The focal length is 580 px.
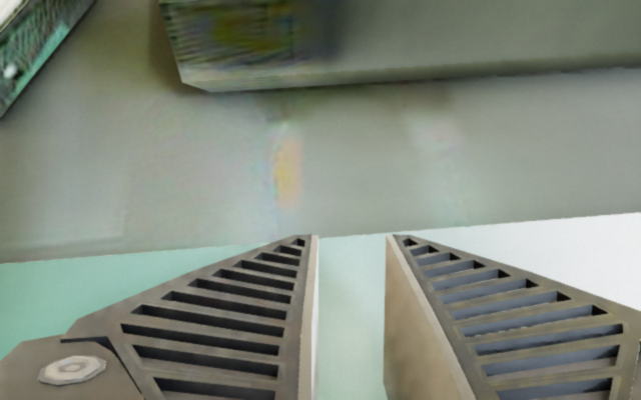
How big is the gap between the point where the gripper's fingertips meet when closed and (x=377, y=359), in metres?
0.037

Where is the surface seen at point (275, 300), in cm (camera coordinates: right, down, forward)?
(-0.5, 1.2, 7.1)

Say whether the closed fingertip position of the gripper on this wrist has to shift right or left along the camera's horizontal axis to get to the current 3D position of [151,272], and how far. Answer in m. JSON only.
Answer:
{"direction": "left", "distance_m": 0.047}

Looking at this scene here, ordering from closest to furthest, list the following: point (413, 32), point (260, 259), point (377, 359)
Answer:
point (260, 259), point (377, 359), point (413, 32)

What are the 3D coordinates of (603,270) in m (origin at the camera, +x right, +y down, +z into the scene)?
(0.070, 0.017, 0.142)

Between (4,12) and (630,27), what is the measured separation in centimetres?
17.1

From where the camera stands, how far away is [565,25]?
154 millimetres

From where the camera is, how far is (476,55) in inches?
6.32

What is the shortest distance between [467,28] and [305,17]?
1.69 inches

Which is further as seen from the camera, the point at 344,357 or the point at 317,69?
the point at 317,69

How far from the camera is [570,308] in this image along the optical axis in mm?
66

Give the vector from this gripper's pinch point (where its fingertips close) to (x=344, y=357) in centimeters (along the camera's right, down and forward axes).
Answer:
(0.0, 1.6, 3.2)

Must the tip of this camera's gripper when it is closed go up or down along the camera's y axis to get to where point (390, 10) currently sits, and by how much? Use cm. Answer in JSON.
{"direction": "up", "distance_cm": 6.7}

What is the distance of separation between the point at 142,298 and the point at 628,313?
0.183 ft

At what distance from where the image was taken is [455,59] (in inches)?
6.34

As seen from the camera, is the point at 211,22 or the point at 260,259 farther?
the point at 211,22

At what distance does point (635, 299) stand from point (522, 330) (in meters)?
0.097

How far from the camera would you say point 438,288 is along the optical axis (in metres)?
0.075

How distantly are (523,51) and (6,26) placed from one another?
14.5 cm

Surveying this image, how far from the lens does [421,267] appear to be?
8.0cm

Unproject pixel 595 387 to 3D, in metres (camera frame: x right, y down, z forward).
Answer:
(0.024, 0.016, 0.050)

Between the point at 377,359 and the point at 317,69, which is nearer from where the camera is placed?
the point at 377,359

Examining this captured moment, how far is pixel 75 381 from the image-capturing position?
0.050m

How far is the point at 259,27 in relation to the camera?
14.5 centimetres

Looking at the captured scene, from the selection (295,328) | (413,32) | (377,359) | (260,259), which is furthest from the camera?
(413,32)

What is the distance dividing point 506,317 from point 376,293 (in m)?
0.077

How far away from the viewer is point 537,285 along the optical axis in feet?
0.241
